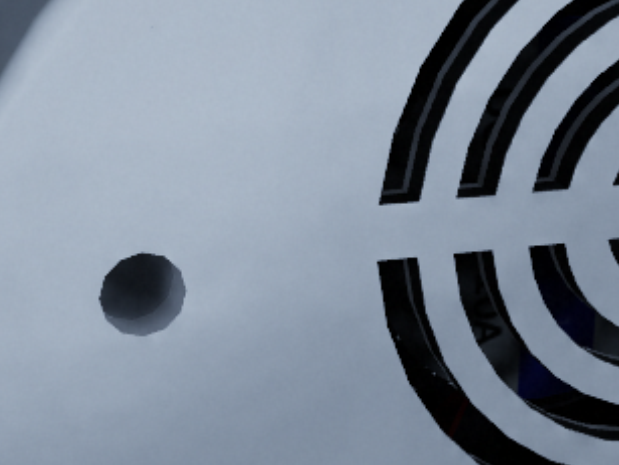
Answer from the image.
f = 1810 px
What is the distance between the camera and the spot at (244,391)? 72 mm
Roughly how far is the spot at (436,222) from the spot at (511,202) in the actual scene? 3 mm
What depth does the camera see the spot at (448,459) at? 76 mm
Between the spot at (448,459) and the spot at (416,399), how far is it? 3 mm
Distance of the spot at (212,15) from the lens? 67 mm
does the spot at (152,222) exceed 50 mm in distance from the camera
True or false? true
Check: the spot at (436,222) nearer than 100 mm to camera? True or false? true
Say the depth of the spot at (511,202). 74 mm
